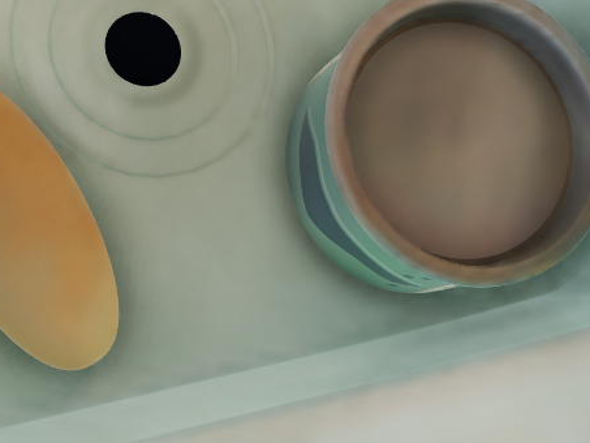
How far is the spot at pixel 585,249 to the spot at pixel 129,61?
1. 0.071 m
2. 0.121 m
2
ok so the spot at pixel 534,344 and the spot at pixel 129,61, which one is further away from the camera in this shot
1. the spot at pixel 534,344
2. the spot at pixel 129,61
2
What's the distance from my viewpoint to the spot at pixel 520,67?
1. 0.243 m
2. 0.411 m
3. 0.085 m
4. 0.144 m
1
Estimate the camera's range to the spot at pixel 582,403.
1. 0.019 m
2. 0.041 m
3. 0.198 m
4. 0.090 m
3
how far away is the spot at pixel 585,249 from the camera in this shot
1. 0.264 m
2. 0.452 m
1
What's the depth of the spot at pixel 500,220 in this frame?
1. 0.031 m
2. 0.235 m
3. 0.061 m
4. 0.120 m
2
